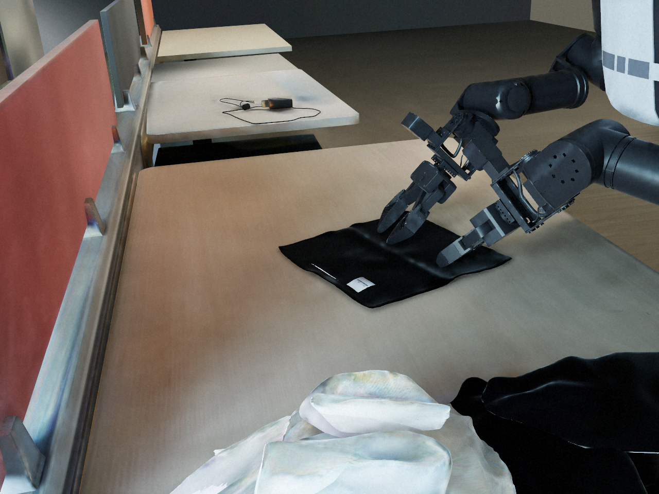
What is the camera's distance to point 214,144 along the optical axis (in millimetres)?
2496

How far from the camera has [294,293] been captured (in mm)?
1146

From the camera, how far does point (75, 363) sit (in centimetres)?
88.9

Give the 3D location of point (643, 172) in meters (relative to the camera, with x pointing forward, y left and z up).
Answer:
(0.868, -0.408, 0.097)

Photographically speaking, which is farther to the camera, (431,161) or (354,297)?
(431,161)

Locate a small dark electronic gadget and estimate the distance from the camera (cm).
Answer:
(279, 101), 239.1 cm

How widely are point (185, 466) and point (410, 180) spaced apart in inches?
40.91

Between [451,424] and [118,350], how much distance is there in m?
0.535

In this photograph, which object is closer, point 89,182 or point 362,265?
point 362,265

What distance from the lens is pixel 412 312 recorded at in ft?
3.497

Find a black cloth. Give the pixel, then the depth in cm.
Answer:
[616,393], 68.1 cm

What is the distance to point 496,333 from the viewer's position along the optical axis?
999 millimetres

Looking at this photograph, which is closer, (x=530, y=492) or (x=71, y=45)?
(x=530, y=492)

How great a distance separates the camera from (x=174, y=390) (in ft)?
2.975

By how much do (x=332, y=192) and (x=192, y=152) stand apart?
3.237ft

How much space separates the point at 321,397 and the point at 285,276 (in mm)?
593

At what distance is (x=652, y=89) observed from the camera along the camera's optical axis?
3.156 feet

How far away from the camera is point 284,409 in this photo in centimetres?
85.9

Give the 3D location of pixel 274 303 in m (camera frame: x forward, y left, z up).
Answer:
(1.116, 0.092, -0.094)
